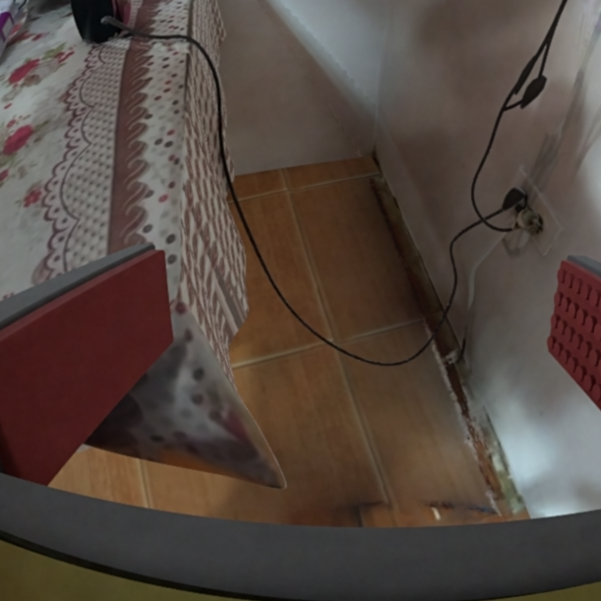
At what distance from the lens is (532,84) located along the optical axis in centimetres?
36.6

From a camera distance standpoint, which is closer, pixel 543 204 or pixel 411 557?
pixel 411 557

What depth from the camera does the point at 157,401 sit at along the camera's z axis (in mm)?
235

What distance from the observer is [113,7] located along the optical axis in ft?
1.212

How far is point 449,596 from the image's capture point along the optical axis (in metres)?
0.017

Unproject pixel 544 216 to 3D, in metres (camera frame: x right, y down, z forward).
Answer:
(0.322, -0.112, 0.536)

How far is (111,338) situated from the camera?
0.243 ft

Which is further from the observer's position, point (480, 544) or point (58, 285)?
point (58, 285)

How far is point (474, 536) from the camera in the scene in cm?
2.0

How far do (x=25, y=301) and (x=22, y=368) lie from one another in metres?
0.012

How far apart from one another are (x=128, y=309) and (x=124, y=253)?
0.014 m

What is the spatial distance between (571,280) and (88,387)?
8.9cm

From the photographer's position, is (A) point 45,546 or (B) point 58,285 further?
(B) point 58,285

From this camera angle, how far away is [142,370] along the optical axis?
8.6 cm

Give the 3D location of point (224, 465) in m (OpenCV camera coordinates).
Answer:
(-0.044, 0.091, 0.240)

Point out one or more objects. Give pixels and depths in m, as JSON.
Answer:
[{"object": "black cord", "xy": [200, 46], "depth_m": 0.372}]

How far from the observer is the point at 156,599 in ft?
0.055
